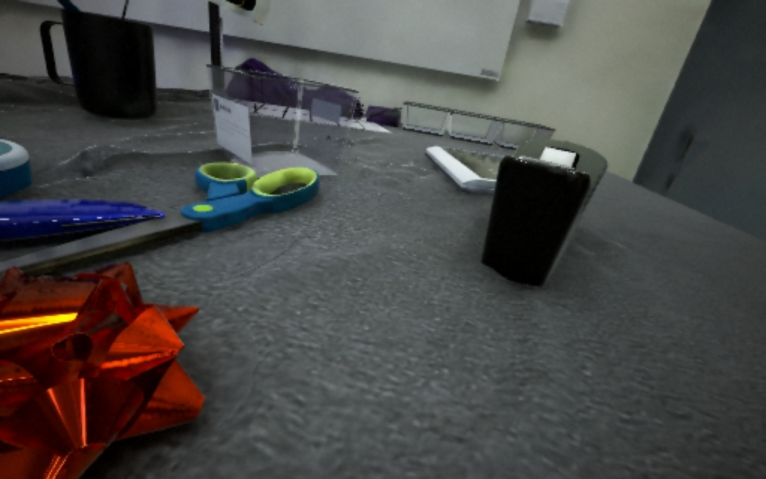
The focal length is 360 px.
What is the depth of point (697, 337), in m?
0.177
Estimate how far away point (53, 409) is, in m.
0.068
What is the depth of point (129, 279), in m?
0.106
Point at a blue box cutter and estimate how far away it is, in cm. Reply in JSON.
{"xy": [68, 222], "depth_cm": 15.9}
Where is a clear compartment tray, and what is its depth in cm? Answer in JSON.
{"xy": [434, 123], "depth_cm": 78.8}
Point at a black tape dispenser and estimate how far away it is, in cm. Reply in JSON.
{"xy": [557, 207], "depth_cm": 17.0}
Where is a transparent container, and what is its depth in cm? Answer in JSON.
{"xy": [255, 126], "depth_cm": 27.1}
